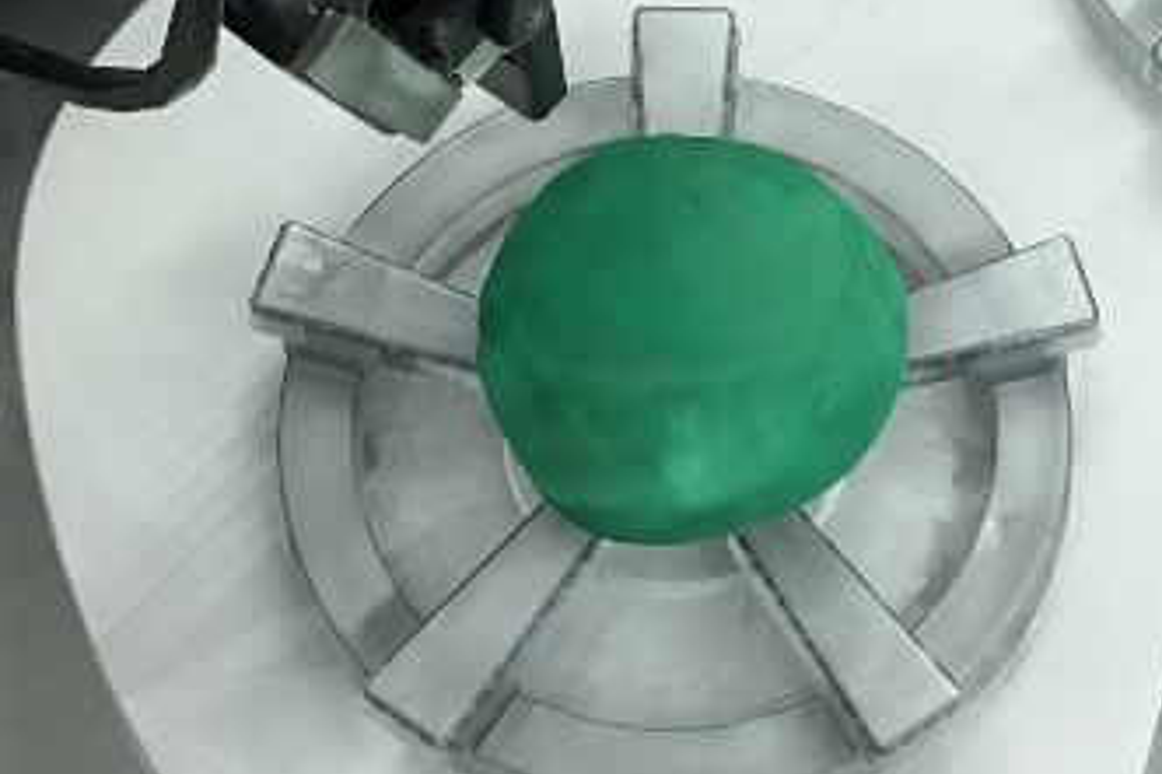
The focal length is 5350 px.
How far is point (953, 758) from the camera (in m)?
0.874
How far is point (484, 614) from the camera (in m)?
0.853
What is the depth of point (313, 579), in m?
0.868
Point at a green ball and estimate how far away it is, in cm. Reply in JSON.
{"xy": [694, 306], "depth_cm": 82.0}
